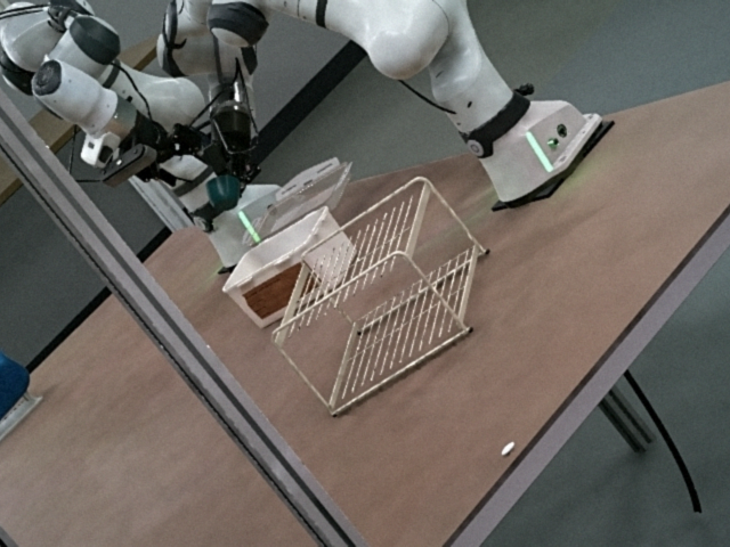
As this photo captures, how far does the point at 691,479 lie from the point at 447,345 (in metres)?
0.97

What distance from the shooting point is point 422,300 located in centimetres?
391.1

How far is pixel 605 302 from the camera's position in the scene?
335.4cm

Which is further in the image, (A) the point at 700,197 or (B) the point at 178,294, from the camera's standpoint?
(B) the point at 178,294

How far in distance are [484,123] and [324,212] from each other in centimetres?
53.4

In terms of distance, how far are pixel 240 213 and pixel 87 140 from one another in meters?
0.68

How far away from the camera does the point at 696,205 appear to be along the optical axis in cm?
342.6

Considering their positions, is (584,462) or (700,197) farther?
(584,462)

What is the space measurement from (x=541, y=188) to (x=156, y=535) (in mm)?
859

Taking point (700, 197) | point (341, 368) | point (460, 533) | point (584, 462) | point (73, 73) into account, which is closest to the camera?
point (460, 533)

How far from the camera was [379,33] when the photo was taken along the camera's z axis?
380.6 cm

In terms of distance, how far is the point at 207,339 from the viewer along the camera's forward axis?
4595 mm

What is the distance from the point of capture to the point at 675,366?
4.91 metres

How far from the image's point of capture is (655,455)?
182.32 inches

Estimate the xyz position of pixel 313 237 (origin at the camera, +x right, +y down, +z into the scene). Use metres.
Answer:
(-0.095, -0.066, 4.282)

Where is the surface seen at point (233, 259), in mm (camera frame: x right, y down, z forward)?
(-272, -29, 4837)

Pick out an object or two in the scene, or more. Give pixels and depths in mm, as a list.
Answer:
- teal cup [225, 189]: 4293 mm
- white wire rack [465, 294]: 3713 mm
- white storage box [283, 226]: 4431 mm

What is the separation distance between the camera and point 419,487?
3.25 m
